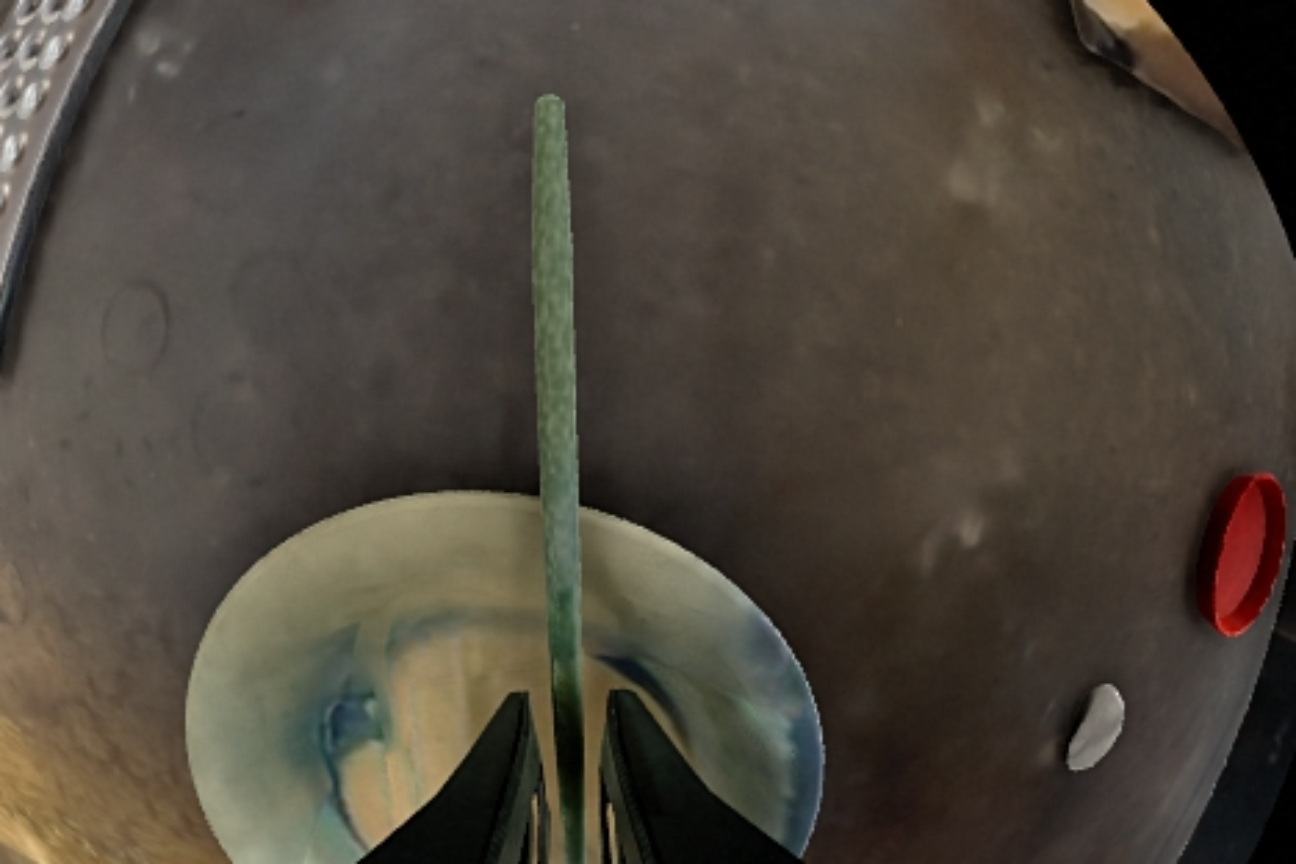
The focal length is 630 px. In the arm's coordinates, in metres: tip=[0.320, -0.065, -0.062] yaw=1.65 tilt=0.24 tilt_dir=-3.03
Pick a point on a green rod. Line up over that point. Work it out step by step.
Green rod: pixel (555, 358)
Spot straight below the gripper: (566, 713)
Error right in the picture ≈ 0.000 m
Error up in the picture ≈ 0.056 m
Picture right, in the arm's axes = (cos(yaw), sin(yaw)) = (cos(1.65), sin(1.65)) = (-0.079, 0.997)
Picture up, in the arm's axes = (-sin(yaw), cos(yaw)) = (-0.997, -0.079)
Move = error right * picture right + error up * picture up = 0.000 * (-0.079, 0.997) + 0.056 * (-0.997, -0.079) = (-0.056, -0.004) m
Target = tip + move = (0.320, -0.065) + (-0.056, -0.004) = (0.264, -0.069) m
Distance to move = sqrt((-0.056)^2 + (-0.004)^2) = 0.056 m
Lined up before the move (within 0.02 m)? 0.056 >= 0.02, so no
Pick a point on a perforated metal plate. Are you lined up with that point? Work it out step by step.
Perforated metal plate: pixel (23, 92)
Spot straight below the gripper: (566, 713)
Error right in the picture ≈ -0.128 m
Error up in the picture ≈ 0.136 m
Picture right, in the arm's axes = (cos(yaw), sin(yaw)) = (cos(1.65), sin(1.65)) = (-0.079, 0.997)
Picture up, in the arm's axes = (-sin(yaw), cos(yaw)) = (-0.997, -0.079)
Move = error right * picture right + error up * picture up = -0.128 * (-0.079, 0.997) + 0.136 * (-0.997, -0.079) = (-0.125, -0.138) m
Target = tip + move = (0.320, -0.065) + (-0.125, -0.138) = (0.195, -0.203) m
Distance to move = sqrt((-0.125)^2 + (-0.138)^2) = 0.186 m
Lined up (within 0.02 m)? 0.186 >= 0.02, so no
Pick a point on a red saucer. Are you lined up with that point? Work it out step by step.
Red saucer: pixel (1250, 522)
Spot straight below the gripper: (566, 713)
Error right in the picture ≈ 0.216 m
Error up in the picture ≈ 0.014 m
Picture right, in the arm's axes = (cos(yaw), sin(yaw)) = (cos(1.65), sin(1.65)) = (-0.079, 0.997)
Picture up, in the arm's axes = (-sin(yaw), cos(yaw)) = (-0.997, -0.079)
Move = error right * picture right + error up * picture up = 0.216 * (-0.079, 0.997) + 0.014 * (-0.997, -0.079) = (-0.031, 0.214) m
Target = tip + move = (0.320, -0.065) + (-0.031, 0.214) = (0.289, 0.149) m
Distance to move = sqrt((-0.031)^2 + 0.214^2) = 0.216 m
Lined up (within 0.02 m)? 0.216 >= 0.02, so no
